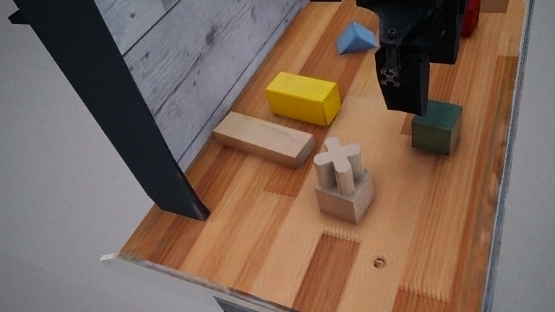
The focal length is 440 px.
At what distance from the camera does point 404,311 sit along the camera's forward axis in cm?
26.6

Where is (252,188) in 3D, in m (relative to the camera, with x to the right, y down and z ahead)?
(-0.020, 0.026, 0.361)

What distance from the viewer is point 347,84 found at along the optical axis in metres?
0.427

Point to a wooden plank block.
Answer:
(248,140)

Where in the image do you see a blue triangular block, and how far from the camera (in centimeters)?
[360, 40], 45.0 centimeters

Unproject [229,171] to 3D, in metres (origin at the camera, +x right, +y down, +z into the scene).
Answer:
(-0.041, 0.013, 0.381)

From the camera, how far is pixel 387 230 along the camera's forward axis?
0.306m

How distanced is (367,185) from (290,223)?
6.5 cm

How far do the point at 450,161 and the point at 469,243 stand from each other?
72 mm

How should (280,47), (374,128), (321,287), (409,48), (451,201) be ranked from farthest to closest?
(280,47)
(374,128)
(451,201)
(321,287)
(409,48)

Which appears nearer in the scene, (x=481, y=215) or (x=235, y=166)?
(x=481, y=215)

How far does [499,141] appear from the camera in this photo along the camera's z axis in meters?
0.338

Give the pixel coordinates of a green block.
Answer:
(432, 136)

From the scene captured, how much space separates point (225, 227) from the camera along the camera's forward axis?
0.340 metres

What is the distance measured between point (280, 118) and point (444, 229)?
18.2 centimetres

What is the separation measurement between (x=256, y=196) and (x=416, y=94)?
0.156m

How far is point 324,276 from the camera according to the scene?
0.293 metres

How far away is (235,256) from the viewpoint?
1.049 feet

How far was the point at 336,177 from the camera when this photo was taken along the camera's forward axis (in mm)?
292

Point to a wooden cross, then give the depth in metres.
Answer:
(347, 157), 0.288 metres

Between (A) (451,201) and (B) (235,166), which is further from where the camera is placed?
(B) (235,166)

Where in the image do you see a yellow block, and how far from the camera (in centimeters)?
(293, 94), 38.6 centimeters
